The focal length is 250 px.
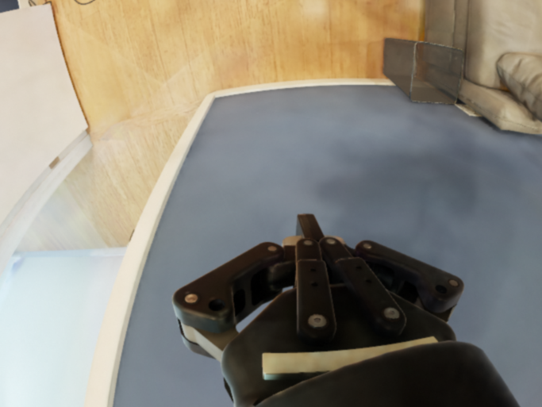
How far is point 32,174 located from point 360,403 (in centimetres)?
133.1

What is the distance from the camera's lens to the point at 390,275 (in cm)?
11.7

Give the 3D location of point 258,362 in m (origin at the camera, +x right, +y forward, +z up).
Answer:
(-0.004, 0.061, -0.044)

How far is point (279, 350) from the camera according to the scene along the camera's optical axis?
66 mm

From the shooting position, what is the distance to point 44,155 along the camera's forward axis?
85.0 centimetres

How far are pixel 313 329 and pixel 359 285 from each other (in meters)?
0.028

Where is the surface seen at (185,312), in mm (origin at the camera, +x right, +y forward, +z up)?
(-29, 78, -37)

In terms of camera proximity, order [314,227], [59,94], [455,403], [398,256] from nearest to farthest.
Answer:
[455,403], [398,256], [314,227], [59,94]

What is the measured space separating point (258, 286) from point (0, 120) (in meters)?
1.238

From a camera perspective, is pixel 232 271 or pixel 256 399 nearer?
pixel 256 399

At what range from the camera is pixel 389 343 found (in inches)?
2.58

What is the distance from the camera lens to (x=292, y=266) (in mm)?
118

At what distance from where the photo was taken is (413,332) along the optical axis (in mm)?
68

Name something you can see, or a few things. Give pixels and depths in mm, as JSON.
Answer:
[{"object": "trash bin", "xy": [442, 75], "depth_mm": 893}, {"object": "sofa pillow", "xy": [518, 72], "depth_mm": 541}]

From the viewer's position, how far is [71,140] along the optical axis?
1053 millimetres

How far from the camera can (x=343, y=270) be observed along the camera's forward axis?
0.097 m

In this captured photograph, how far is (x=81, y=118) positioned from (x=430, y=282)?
5.388 feet

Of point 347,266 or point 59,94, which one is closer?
point 347,266
